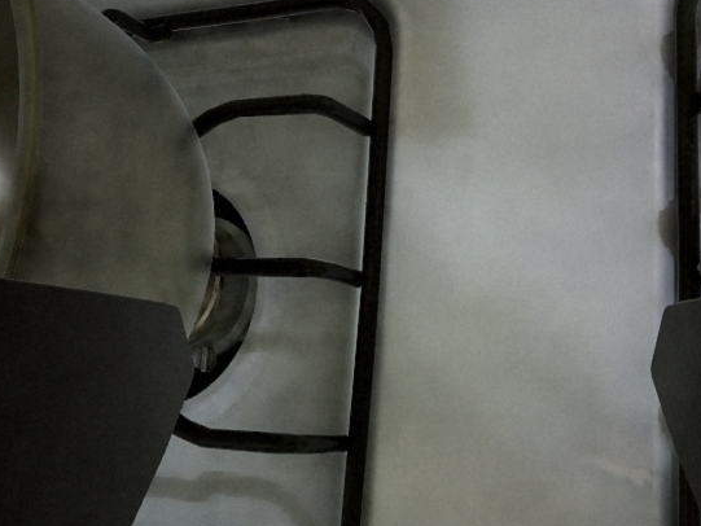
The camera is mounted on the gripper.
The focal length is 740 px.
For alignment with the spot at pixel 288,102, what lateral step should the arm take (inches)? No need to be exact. It comes to 2 inches left.
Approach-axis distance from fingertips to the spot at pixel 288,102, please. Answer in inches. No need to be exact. Looks like 7 inches.
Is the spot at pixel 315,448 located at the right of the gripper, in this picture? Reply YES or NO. NO
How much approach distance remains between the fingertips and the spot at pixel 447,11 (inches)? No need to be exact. 8 inches ahead.
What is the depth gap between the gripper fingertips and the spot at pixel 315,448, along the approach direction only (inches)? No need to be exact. 3 inches from the fingertips.
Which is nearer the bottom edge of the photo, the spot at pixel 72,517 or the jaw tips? The spot at pixel 72,517 is nearer the bottom of the photo than the jaw tips.
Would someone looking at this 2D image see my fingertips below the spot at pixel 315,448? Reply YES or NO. NO.
